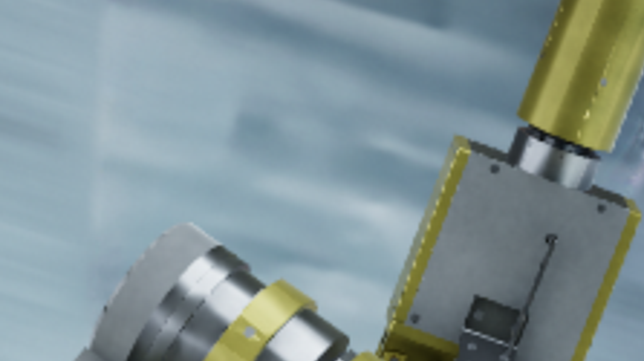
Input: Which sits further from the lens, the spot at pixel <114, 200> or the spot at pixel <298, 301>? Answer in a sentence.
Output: Between the spot at pixel <114, 200> and the spot at pixel <298, 301>, the one that lies farther from the camera is the spot at pixel <114, 200>.
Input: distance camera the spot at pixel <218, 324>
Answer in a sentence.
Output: The depth at the spot at pixel <218, 324> is 127 centimetres.
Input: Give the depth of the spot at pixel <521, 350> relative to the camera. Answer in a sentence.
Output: The spot at pixel <521, 350> appears at a camera distance of 164 centimetres.
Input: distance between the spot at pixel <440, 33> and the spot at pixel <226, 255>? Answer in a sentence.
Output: Measured point to point, the spot at pixel <440, 33> and the spot at pixel <226, 255> are 190 centimetres apart.
